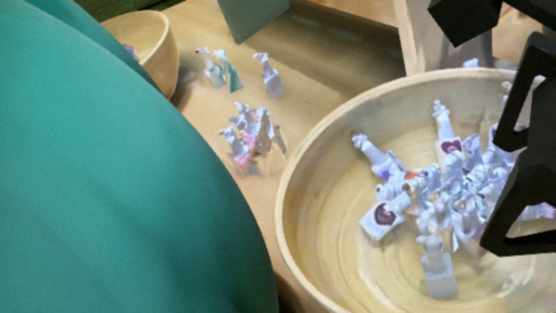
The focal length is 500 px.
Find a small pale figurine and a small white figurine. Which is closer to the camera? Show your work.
Small pale figurine: pixel (275, 85), depth ≈ 73.9 cm
Small white figurine: pixel (378, 227), depth ≈ 47.7 cm
Compare the depths: 47.7 < 73.9
Closer to the camera: small white figurine
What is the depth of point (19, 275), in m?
0.15
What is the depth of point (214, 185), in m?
0.30
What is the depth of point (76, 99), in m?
0.23
